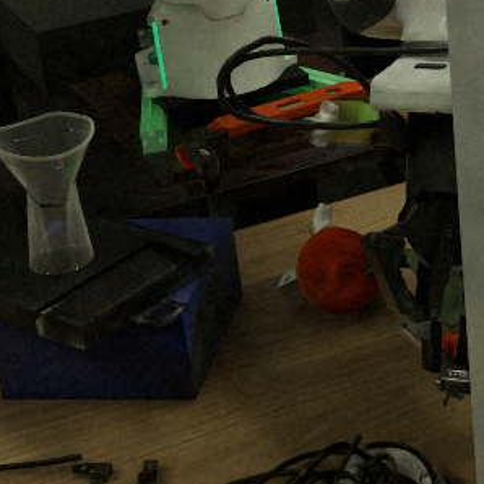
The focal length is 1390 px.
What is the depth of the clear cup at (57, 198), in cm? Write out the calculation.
Actual size ≈ 13.2 cm
Endpoints: (34, 117), (78, 269)
Apparent size = √((78 - 34)² + (269 - 117)²) = 158 px
Distance = focal length × actual size / apparent size = 1390 × 13.2 / 158 = 116.1 cm
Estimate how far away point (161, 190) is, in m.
1.462
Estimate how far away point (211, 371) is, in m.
1.174
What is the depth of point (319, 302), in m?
1.222
